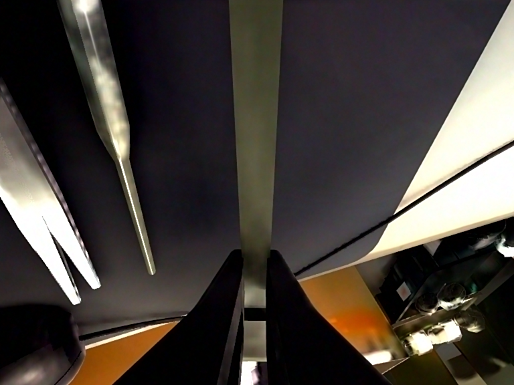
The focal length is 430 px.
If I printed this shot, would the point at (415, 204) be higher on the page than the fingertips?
yes
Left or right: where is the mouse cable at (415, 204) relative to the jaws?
right
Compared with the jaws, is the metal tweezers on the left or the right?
left
